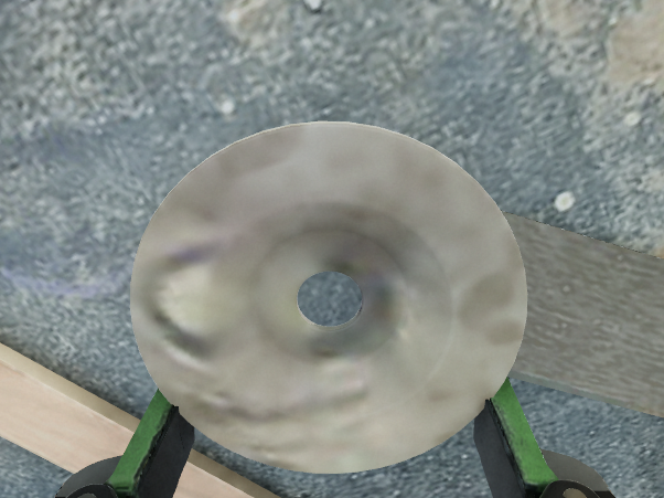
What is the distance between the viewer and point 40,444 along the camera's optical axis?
21.7 cm

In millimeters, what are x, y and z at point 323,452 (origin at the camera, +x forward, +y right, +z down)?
(142, -2, 58)

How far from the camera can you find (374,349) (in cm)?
14.3

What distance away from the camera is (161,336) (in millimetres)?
128

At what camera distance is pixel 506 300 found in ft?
0.406

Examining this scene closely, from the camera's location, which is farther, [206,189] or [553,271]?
[553,271]

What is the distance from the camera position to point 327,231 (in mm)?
129

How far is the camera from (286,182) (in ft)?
0.371

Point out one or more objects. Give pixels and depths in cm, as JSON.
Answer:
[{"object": "disc", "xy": [446, 285], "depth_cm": 12.4}]

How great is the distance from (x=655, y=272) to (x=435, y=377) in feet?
0.365

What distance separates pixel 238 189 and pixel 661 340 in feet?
0.596

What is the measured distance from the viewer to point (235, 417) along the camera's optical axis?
0.454 ft

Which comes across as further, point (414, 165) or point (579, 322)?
point (579, 322)

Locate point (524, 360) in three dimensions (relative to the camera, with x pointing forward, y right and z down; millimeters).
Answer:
(203, 79, 45)

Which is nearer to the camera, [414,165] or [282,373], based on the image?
[414,165]

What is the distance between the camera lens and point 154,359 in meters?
0.130

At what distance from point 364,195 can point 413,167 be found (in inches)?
0.50

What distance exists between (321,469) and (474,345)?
58 mm
